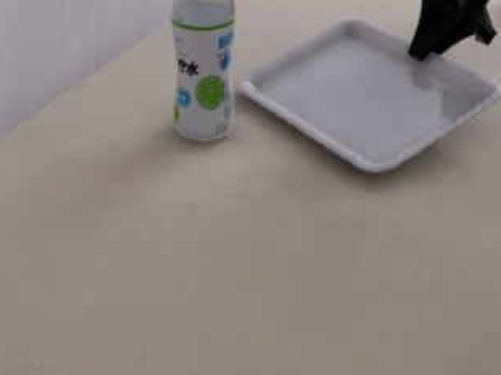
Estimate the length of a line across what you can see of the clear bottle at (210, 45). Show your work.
True size ≈ 6.0 cm
Opposite edges: (174, 45), (231, 45)
Size in the image = 231 − 174 = 57 px
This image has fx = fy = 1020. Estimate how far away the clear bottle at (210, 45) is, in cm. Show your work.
Distance from the camera = focal length × true size ÷ size in the image = 1020 × 6.0 ÷ 57 = 107.4 cm
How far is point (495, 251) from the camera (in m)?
0.91
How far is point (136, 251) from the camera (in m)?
0.92
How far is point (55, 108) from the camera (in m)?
1.17
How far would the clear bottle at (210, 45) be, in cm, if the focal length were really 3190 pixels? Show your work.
Distance from the camera = focal length × true size ÷ size in the image = 3190 × 6.0 ÷ 57 = 335.8 cm
